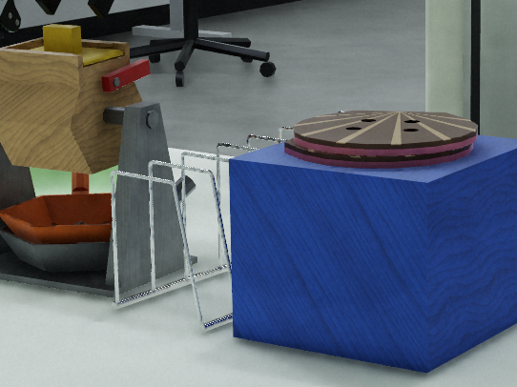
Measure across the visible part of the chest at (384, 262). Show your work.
Physical size ≈ 11.9 cm
Opposite edges: (382, 168), (387, 365)
Size in the image = √((387 - 382)² + (365 - 168)²) = 197 px
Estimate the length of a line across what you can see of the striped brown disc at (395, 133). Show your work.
Physical size ≈ 11.3 cm
Opposite edges: (292, 133), (477, 133)
Size in the image = 477 - 292 = 185 px
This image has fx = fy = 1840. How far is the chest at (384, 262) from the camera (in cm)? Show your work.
Depth = focal length × physical size / size in the image = 1840 × 11.9 / 197 = 111.1 cm
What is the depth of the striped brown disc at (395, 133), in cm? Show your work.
Depth = focal length × physical size / size in the image = 1840 × 11.3 / 185 = 112.4 cm
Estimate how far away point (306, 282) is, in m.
1.118
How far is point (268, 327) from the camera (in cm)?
114.2
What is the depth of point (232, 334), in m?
1.172
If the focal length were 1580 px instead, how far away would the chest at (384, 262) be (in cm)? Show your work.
Depth = focal length × physical size / size in the image = 1580 × 11.9 / 197 = 95.4 cm
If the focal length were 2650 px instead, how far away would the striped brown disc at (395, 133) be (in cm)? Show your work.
Depth = focal length × physical size / size in the image = 2650 × 11.3 / 185 = 161.9 cm
